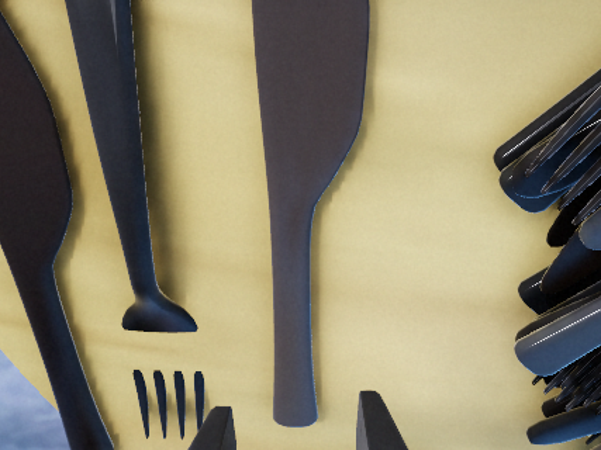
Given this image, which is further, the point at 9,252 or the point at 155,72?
the point at 9,252

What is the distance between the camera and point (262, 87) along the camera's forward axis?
10.9 centimetres

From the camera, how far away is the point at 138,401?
0.170m

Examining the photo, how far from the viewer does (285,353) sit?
0.153m

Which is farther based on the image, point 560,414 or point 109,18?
point 560,414

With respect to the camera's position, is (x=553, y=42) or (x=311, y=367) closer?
(x=553, y=42)

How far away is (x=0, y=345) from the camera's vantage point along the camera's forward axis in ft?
0.520

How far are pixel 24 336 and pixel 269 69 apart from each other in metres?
0.104

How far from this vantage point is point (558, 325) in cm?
12.5

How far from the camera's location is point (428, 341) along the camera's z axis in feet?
0.508

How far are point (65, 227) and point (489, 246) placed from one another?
9.8 cm

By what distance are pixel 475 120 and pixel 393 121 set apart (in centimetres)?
1.7

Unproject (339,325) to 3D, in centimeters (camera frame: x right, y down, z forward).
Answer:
(1.1, 2.7, 15.2)

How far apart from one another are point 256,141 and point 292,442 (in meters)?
0.110

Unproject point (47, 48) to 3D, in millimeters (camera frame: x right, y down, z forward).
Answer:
(-48, -33, 108)

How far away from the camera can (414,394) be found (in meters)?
0.169

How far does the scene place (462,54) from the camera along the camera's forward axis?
0.107m

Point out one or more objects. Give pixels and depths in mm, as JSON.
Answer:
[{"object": "dark knife", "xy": [294, 78], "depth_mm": 108}]
